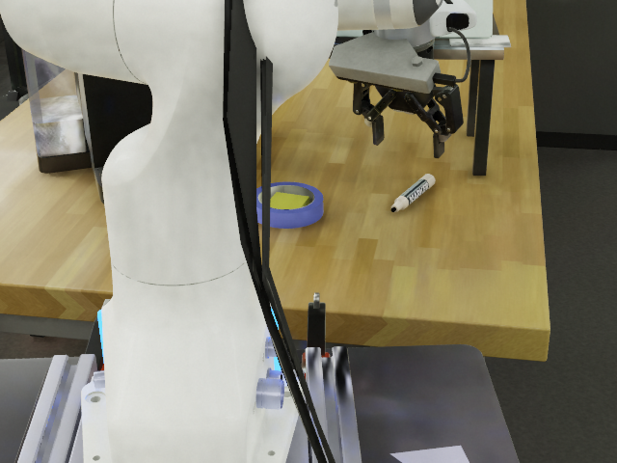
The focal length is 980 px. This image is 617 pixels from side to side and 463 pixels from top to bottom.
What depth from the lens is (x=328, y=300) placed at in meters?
1.145

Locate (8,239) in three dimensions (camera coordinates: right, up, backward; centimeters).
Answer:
(-39.6, -1.1, -129.3)

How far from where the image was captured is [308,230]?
1.305m

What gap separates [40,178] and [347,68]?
21.16 inches

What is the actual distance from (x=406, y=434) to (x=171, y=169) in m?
0.372

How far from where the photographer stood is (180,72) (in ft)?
2.075

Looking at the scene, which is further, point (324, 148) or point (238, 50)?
point (324, 148)

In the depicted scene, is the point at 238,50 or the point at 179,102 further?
the point at 179,102

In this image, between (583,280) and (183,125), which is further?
(583,280)

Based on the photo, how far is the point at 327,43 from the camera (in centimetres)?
63.6

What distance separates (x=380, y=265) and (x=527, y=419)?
3.241ft

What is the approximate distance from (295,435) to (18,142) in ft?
3.150

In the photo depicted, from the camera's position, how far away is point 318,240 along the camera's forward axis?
1.278 metres

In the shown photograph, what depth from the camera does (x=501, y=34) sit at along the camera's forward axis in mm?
2098

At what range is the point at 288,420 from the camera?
0.791m

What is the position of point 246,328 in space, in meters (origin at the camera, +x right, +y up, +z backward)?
(-0.048, -0.074, -0.752)

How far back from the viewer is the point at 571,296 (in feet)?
8.190
